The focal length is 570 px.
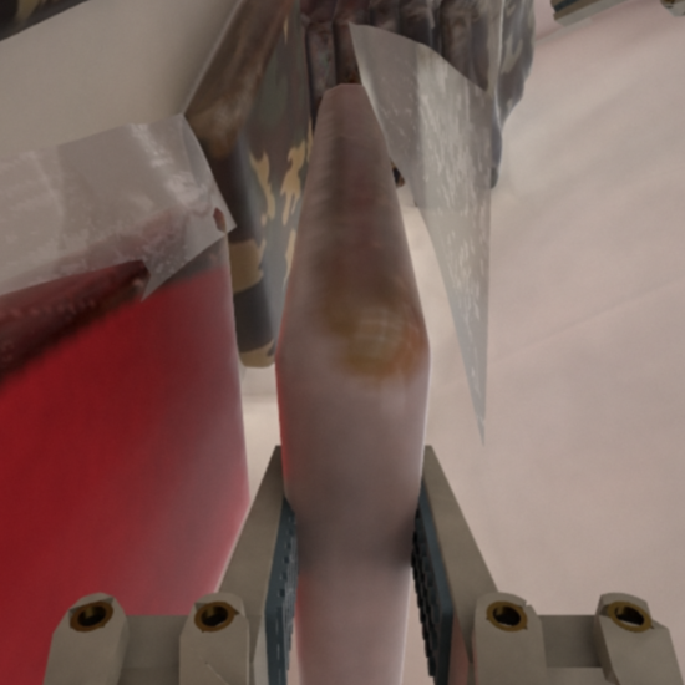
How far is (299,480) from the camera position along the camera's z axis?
11.3 cm

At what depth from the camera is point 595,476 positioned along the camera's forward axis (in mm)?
337

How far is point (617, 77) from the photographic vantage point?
2.286 ft

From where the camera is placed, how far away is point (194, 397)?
0.248 m

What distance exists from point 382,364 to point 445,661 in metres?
0.053

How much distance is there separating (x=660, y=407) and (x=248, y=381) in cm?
30.0

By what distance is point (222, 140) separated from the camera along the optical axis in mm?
309

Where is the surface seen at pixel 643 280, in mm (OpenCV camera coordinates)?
(231, -47, 440)

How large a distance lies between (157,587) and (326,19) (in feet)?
1.618

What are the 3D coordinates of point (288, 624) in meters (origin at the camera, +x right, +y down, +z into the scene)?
(-0.010, 0.052, 0.105)

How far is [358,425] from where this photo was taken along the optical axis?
10.3 cm

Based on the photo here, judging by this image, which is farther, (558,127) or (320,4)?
(558,127)

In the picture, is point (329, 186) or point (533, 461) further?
point (533, 461)

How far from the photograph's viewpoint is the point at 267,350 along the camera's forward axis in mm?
429

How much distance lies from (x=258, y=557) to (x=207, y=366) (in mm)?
166

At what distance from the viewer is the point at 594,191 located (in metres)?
0.559

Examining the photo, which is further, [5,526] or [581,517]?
[581,517]
